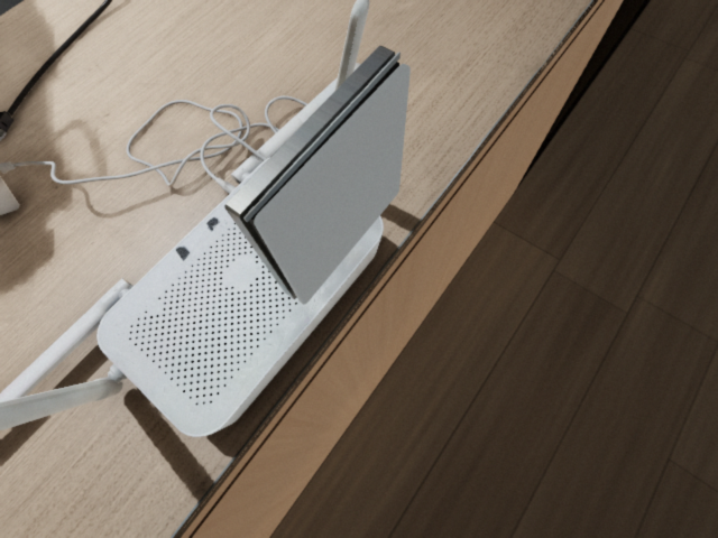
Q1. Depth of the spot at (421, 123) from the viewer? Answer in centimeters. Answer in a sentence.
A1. The spot at (421, 123) sits about 37.3 centimeters away.

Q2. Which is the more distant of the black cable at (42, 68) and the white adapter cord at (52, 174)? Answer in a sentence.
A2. The more distant is the black cable.

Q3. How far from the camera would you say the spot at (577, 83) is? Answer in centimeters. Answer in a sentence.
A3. It's roughly 84.5 centimeters from the lens.

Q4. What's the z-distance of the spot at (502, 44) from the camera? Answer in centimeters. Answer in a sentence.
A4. It's roughly 40.9 centimeters from the lens.

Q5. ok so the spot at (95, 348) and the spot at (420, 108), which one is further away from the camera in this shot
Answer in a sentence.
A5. The spot at (420, 108), it's more distant.

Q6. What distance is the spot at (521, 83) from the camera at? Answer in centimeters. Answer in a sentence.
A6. It's roughly 38.7 centimeters from the lens.

